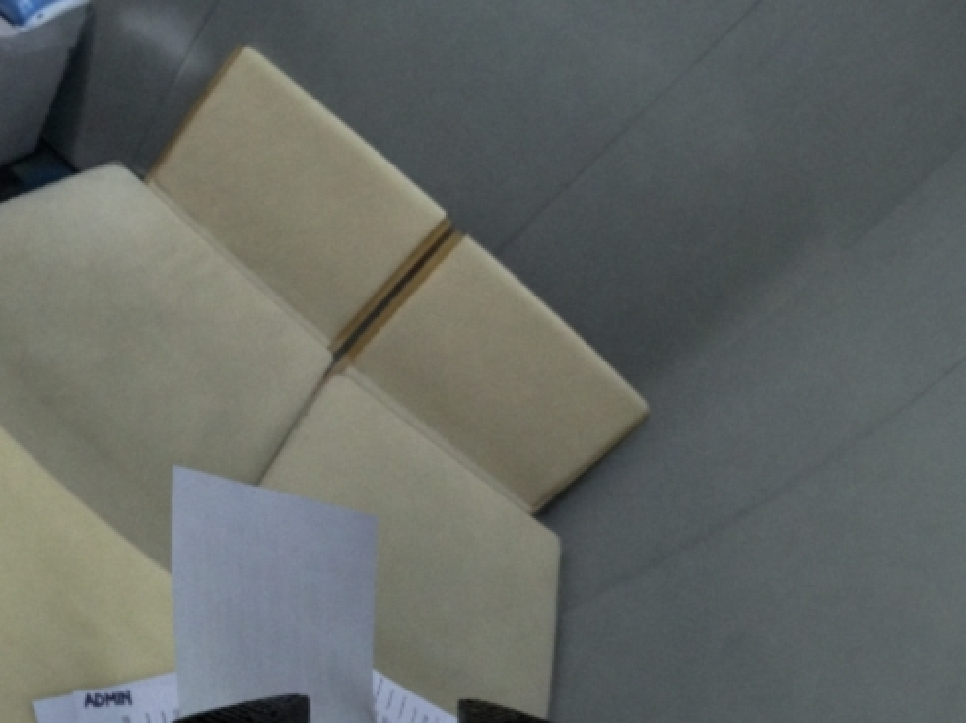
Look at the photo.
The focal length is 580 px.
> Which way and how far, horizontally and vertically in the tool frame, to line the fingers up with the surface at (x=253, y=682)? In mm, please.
It's 75 millimeters to the left and 46 millimeters down in the gripper's frame.
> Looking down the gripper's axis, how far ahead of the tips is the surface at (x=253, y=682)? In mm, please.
Around 104 millimeters to go.
